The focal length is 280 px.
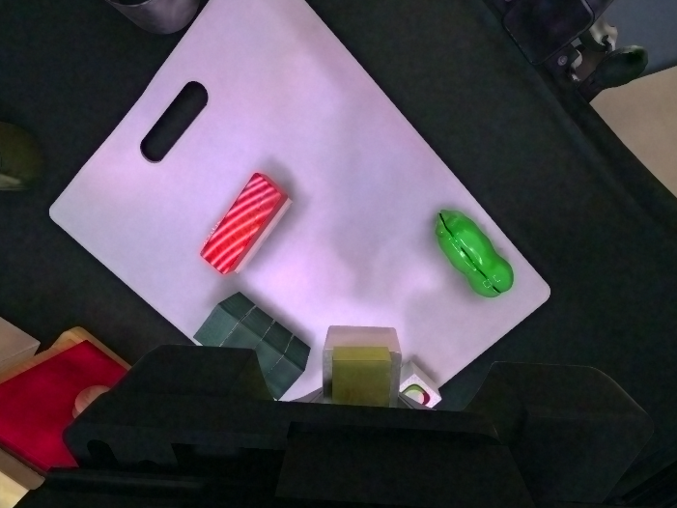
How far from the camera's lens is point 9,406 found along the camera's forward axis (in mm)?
201

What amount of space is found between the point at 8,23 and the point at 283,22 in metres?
0.219

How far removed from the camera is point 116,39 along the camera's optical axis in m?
0.231

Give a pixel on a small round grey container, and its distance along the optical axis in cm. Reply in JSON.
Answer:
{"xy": [178, 7], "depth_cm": 20.9}

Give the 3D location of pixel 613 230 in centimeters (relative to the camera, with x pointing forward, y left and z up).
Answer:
(23.0, -24.0, 2.0)

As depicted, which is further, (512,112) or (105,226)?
(105,226)

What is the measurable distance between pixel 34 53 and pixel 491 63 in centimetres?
36.3

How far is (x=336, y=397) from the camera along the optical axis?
11.6cm

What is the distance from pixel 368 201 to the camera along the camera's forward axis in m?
0.233

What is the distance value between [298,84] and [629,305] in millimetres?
348

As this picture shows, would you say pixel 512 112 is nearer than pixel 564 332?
Yes

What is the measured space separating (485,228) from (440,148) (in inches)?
3.03

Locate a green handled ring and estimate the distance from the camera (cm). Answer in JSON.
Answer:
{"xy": [26, 166], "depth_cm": 24.2}

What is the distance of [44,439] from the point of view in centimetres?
20.0

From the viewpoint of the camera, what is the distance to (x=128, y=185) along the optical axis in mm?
244

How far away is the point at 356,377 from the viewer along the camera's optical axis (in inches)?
4.50

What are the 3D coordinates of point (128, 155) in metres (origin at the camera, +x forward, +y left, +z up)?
(0.239, 0.172, 0.081)

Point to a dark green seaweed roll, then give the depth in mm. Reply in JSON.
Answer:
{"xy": [215, 322], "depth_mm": 222}

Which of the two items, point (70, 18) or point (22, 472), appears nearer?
point (22, 472)

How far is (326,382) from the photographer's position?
5.08 inches
